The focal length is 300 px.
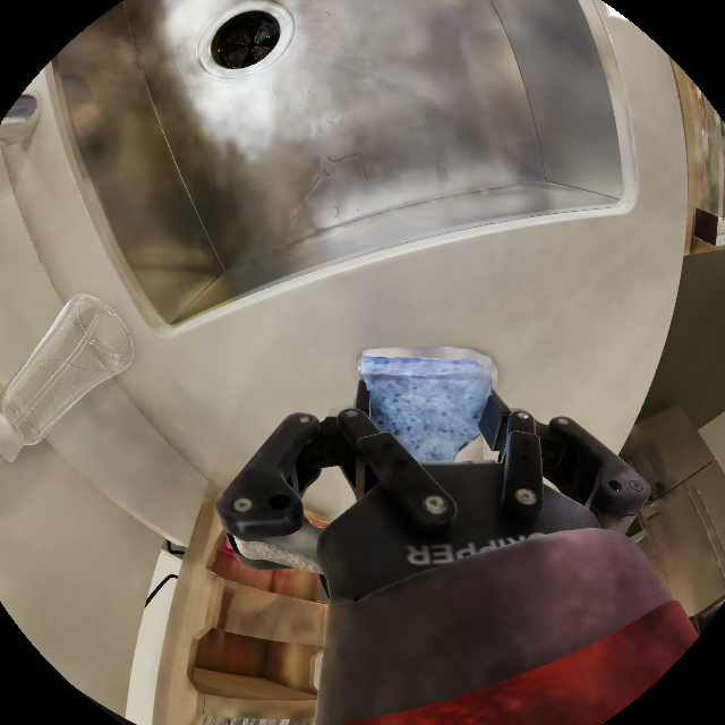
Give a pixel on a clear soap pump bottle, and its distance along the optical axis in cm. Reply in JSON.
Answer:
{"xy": [31, 409], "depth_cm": 10.9}

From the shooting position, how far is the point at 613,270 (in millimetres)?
175

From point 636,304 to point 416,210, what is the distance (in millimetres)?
235

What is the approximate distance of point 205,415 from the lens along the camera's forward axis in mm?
275

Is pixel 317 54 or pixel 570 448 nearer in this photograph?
pixel 570 448

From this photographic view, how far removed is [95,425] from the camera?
0.692ft

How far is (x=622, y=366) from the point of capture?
0.768 ft

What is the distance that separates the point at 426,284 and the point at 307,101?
256 millimetres

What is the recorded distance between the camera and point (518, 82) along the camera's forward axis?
19.6 cm

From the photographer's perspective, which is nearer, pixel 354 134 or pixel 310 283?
pixel 310 283

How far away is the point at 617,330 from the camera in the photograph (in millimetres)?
208

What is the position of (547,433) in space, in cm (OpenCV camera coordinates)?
(8.1, 3.1, 11.1)

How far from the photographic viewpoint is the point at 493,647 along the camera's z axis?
0.82 inches

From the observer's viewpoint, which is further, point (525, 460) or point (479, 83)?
point (479, 83)

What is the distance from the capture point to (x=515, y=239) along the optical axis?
0.17 m

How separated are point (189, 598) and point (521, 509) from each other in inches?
15.16

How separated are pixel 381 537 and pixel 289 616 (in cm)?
32.8

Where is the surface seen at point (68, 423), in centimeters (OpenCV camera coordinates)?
(-27.5, 5.7, 17.9)
